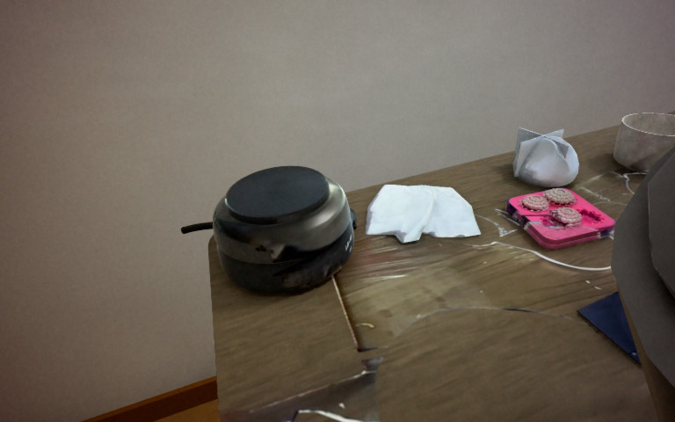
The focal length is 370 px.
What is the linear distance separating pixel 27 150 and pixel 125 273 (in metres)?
0.29

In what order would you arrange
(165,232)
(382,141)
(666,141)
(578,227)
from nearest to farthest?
(578,227) < (666,141) < (165,232) < (382,141)

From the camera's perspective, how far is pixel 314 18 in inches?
26.02

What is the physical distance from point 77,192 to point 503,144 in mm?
950

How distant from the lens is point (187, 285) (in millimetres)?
851

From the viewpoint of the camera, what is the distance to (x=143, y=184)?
2.317 ft

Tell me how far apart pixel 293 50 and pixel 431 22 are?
28.4 centimetres

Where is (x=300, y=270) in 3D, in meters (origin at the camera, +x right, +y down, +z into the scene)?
(-0.035, 0.055, 0.344)

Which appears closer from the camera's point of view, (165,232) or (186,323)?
(165,232)

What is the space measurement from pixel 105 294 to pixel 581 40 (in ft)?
4.00

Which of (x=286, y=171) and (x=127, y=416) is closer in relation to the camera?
(x=286, y=171)

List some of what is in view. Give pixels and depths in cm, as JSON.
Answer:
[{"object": "small electric hot plate", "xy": [254, 227], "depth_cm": 33.6}, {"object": "white crumpled tissue", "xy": [436, 207], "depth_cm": 45.5}]

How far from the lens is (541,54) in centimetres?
85.5

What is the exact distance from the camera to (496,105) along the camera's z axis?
2.904 feet

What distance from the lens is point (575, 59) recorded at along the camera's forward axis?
2.932 ft

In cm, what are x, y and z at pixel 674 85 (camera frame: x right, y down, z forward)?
(95.8, -35.6, 105.4)

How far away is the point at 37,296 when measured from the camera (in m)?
0.75

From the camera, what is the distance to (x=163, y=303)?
2.801 ft
